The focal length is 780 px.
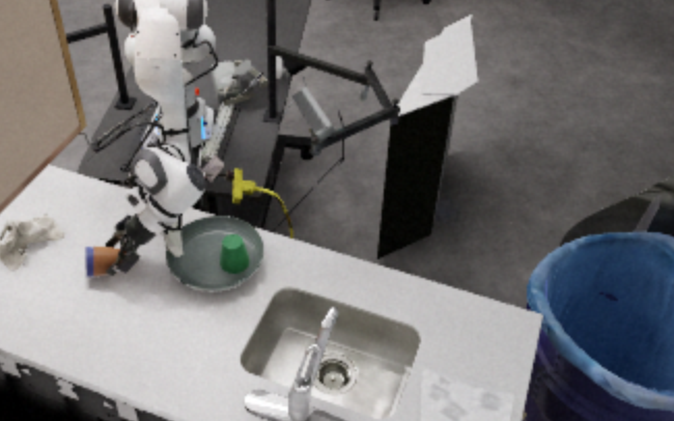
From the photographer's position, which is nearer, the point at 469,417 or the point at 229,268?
the point at 469,417

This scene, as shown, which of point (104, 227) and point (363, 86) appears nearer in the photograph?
point (104, 227)

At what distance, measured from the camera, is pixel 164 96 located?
182.7cm

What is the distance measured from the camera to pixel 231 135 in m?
2.494

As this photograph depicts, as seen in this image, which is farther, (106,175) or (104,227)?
(106,175)

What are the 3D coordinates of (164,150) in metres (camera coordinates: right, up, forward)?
(-0.411, 0.144, 1.840)

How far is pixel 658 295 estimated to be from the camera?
2.249 m

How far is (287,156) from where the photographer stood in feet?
11.835

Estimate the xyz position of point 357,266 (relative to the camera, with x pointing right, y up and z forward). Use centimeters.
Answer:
(5.3, -14.3, 201.6)

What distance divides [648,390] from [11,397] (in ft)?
4.868

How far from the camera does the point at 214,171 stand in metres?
2.273

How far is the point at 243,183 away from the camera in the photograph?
2294 millimetres

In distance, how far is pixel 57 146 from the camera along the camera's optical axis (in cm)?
152.8

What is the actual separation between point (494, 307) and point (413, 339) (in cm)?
21.3

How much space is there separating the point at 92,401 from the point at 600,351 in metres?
1.555

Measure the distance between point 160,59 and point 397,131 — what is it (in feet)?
3.736

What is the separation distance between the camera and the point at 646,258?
220.7 cm
